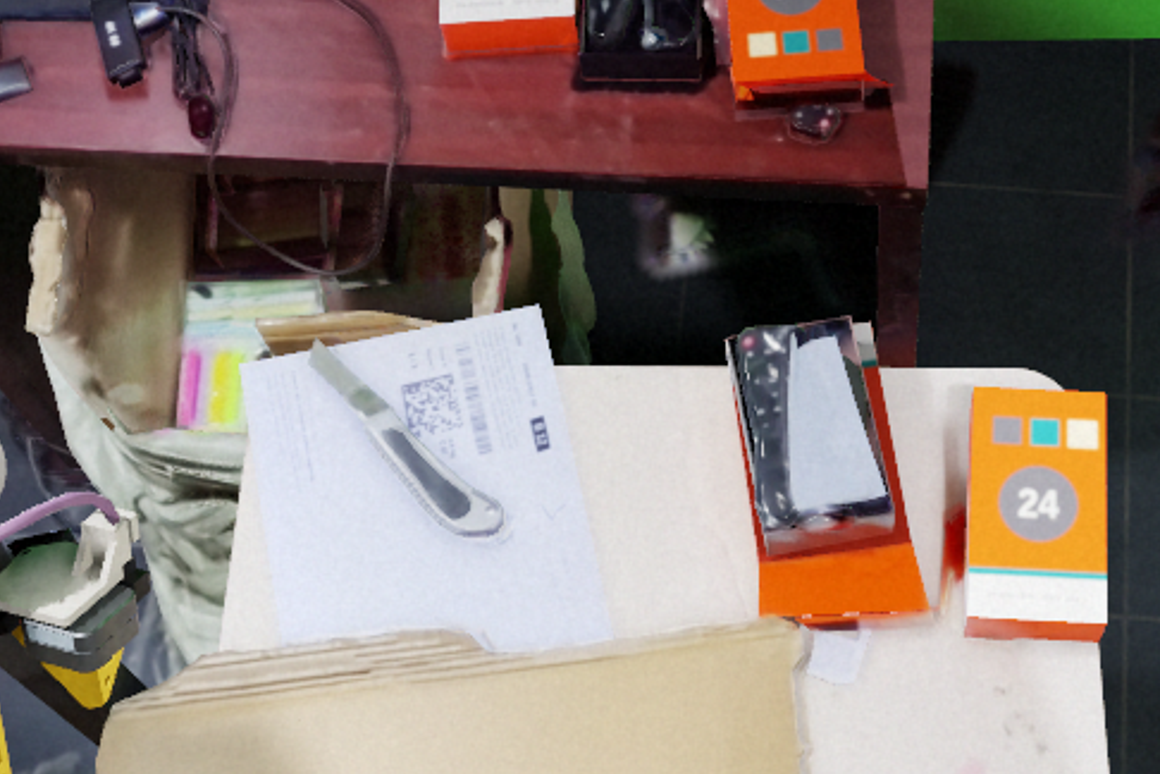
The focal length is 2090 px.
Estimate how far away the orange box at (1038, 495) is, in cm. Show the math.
True size: about 17.2 cm
Edges: (1034, 639), (1041, 389)
Size in the image = sqrt((1041 - 1034)^2 + (639 - 389)^2) = 250 px
Depth = focal length * true size / size in the image = 2090 * 17.2 / 250 = 143.8 cm
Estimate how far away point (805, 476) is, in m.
1.355
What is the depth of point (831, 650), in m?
1.406
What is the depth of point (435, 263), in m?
2.214
